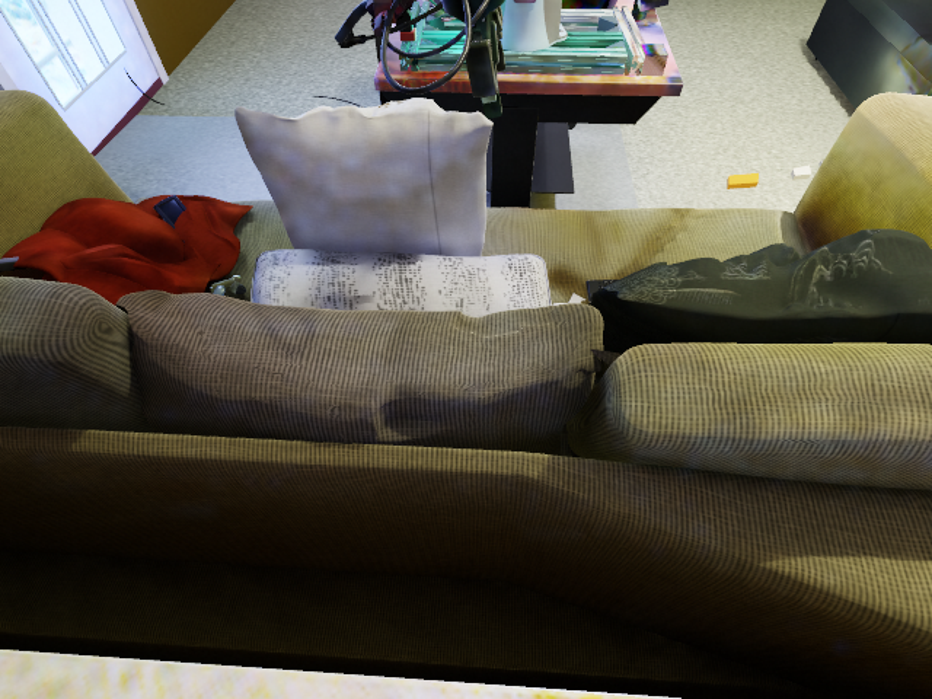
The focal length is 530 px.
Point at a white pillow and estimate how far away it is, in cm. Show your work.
Position in the image: (414, 203)
Endpoints: (258, 169), (486, 179)
Span in pixels = √((486 − 258)² + (179 − 169)²) = 228 px
Actual span ≈ 38.6 cm
Distance from the camera = focal length × actual span ÷ span in pixels = 530 × 38.6 ÷ 228 = 89.7 cm
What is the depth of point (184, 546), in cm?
84.2
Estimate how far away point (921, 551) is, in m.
0.493
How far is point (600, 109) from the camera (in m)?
1.138
